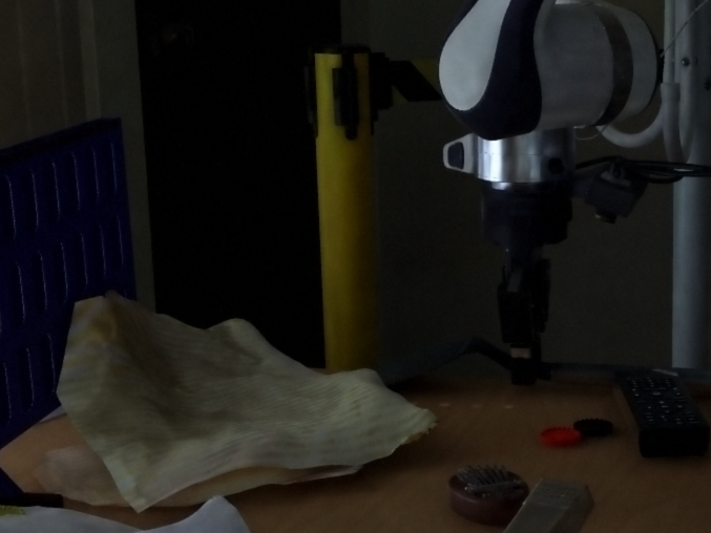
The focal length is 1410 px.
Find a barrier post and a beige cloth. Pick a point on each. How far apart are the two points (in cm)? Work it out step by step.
Barrier post: at (353, 97), depth ≈ 157.5 cm
Beige cloth: at (225, 388), depth ≈ 113.8 cm
Gap across the image ≈ 30.7 cm
Depth gap = 157.5 - 113.8 = 43.7 cm
Distance = √(gap across the image² + depth gap²) = √(30.7² + 43.7²) = 53.4 cm
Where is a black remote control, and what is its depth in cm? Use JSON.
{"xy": [648, 399], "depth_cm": 112.7}
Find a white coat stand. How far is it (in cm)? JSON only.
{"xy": [678, 92], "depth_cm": 131.2}
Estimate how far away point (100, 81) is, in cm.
185.0
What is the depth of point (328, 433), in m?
1.036
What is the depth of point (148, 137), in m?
2.049
